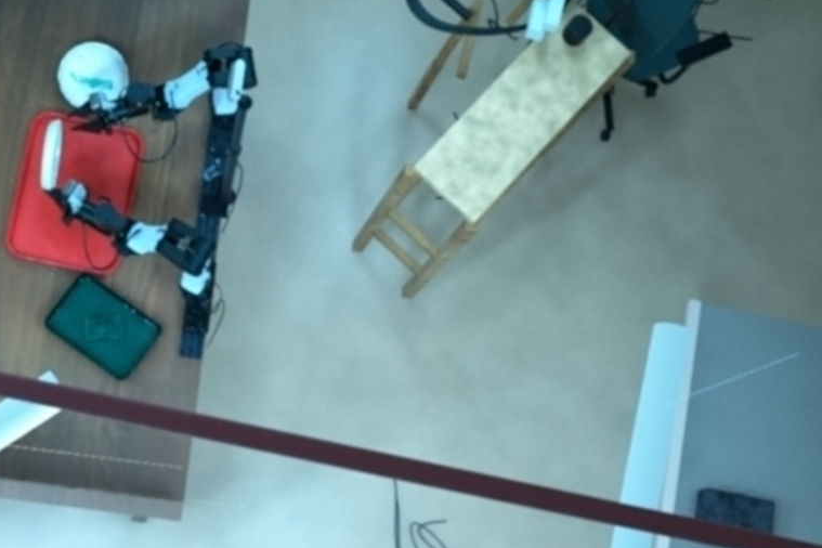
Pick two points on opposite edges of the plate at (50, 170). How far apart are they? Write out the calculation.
True size: about 17.0 cm
Endpoints: (47, 189), (55, 121)
Size in the image = sqrt((55 - 47)^2 + (189 - 121)^2) = 68 px
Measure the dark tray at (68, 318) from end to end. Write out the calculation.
True size: about 26.4 cm
Endpoints: (62, 296), (144, 356)
Size in the image = sqrt((144 - 62)^2 + (356 - 296)^2) = 102 px
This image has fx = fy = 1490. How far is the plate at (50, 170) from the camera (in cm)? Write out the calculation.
Distance = focal length * true size / size in the image = 1490 * 17.0 / 68 = 372.5 cm
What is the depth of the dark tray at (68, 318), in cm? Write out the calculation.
Distance = focal length * true size / size in the image = 1490 * 26.4 / 102 = 385.6 cm
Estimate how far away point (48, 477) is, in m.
3.818
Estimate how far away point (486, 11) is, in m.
5.020
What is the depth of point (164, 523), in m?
4.595
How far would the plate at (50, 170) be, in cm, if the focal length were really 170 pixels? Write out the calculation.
Distance = focal length * true size / size in the image = 170 * 17.0 / 68 = 42.5 cm
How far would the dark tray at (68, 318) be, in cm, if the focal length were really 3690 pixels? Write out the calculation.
Distance = focal length * true size / size in the image = 3690 * 26.4 / 102 = 955.1 cm
